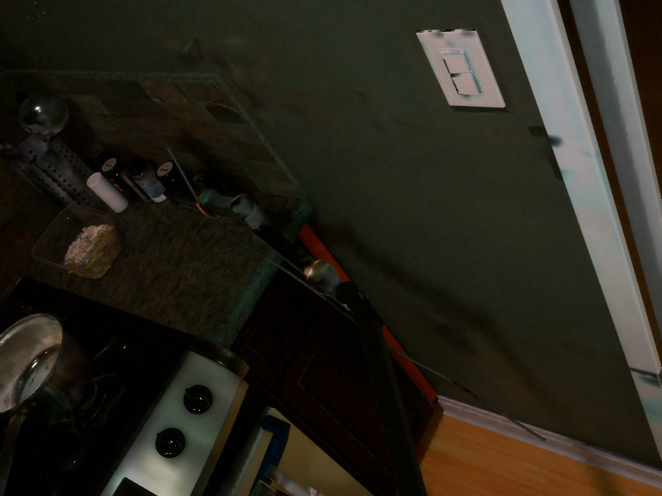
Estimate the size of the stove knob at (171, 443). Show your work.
Real span ≈ 4.6 cm
Endpoints: (155, 443), (185, 443)
Span in pixels = 185 − 155 = 30 px
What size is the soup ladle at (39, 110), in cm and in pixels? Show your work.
Real span ≈ 8.3 cm
Endpoints: (26, 99), (61, 130)
Span in pixels = √((61 − 26)² + (130 − 99)²) = 47 px
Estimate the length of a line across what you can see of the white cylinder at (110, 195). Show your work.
Real span ≈ 9.6 cm
Endpoints: (90, 175), (124, 209)
Span in pixels = √((124 − 90)² + (209 − 175)²) = 48 px
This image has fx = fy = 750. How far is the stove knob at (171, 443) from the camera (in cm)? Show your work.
Distance = focal length × real span / span in pixels = 750 × 4.6 / 30 = 115.0 cm
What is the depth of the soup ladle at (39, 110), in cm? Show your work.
Distance = focal length × real span / span in pixels = 750 × 8.3 / 47 = 132.4 cm
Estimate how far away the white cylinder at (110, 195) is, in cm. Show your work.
Distance = focal length × real span / span in pixels = 750 × 9.6 / 48 = 150.0 cm
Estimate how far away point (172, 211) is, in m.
1.491
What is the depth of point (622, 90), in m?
0.919
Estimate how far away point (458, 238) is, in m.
1.199
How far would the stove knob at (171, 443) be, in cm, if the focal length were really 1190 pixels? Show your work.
Distance = focal length × real span / span in pixels = 1190 × 4.6 / 30 = 182.5 cm
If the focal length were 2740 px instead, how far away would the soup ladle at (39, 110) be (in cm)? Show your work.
Distance = focal length × real span / span in pixels = 2740 × 8.3 / 47 = 483.9 cm
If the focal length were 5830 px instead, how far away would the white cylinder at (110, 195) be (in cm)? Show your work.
Distance = focal length × real span / span in pixels = 5830 × 9.6 / 48 = 1166.0 cm
